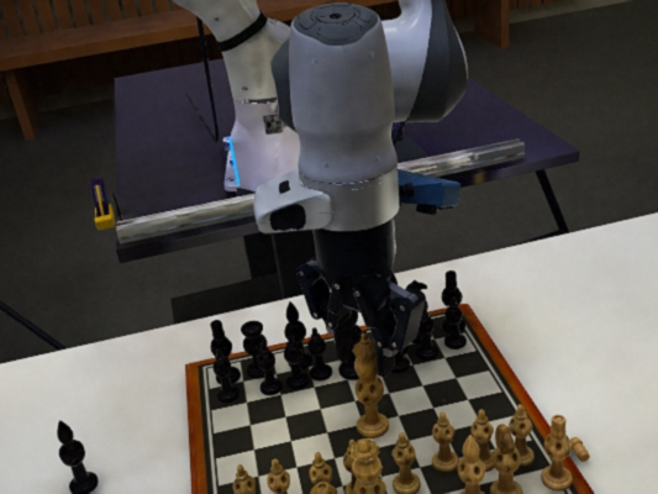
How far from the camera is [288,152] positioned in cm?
114.1

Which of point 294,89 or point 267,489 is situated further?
point 267,489

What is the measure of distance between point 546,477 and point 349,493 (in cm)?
18.7

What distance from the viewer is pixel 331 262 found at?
2.300 feet

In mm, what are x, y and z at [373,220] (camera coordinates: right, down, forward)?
(39, -23, 670)

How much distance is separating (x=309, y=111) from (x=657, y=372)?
52.0 cm

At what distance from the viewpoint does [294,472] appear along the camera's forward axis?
78.6 centimetres

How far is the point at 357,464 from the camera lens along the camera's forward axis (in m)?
0.67

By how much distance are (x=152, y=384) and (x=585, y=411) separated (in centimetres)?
51.3

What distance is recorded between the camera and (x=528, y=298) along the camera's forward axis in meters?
1.02

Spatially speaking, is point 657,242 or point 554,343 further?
point 657,242

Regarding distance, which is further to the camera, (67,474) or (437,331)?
(437,331)

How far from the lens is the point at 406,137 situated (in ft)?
4.26

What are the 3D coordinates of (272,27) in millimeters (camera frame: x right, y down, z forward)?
(-78, -302, 1068)

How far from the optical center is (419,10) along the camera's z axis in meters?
0.71

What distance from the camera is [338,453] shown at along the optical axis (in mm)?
801

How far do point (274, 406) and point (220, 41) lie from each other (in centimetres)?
51.7
